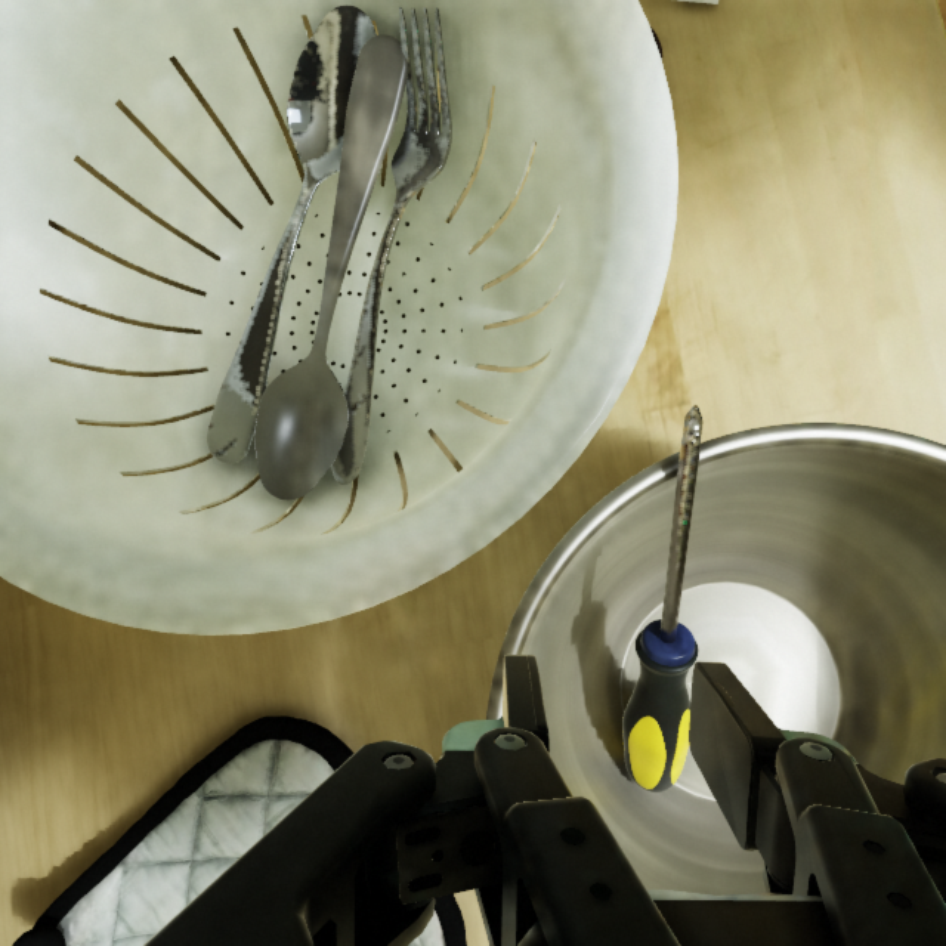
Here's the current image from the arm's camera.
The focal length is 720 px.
(1) Which way, up or down in the wrist camera picture, should the jaws move so they point straight at the screwdriver @ (x=642, y=732)?
Solution: down
(2) does the metal spoons @ (x=308, y=451) fall within 40 cm of gripper tips
(yes/no)
Solution: yes
(3) Pixel (x=732, y=98) or the fork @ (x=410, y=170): which one is nearer the fingertips?
Solution: the fork
(4) how much do i slide the jaws over and up or down so they're lined up on the cutlery @ (x=225, y=439)
Solution: 14.5 cm to the left; 4.0 cm up
(5) Is the screwdriver @ (x=642, y=732) sitting left or right of the fingertips?
Solution: right
(6) Say how the jaws should travel, in their own frame, to arrive at pixel (x=862, y=232).
Solution: 15.8 cm to the right; 13.7 cm up; 21.6 cm forward
(7) Does reaching pixel (x=729, y=226) mean moving the hand left or right?
Solution: right
